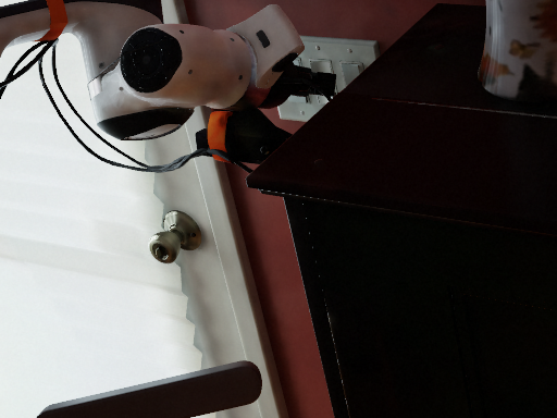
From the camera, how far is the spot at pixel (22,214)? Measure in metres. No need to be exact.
That's 2.3 metres.
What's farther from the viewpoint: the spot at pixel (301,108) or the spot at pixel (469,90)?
Farther: the spot at pixel (301,108)
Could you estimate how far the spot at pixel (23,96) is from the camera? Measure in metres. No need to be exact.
Close to 2.2 metres.
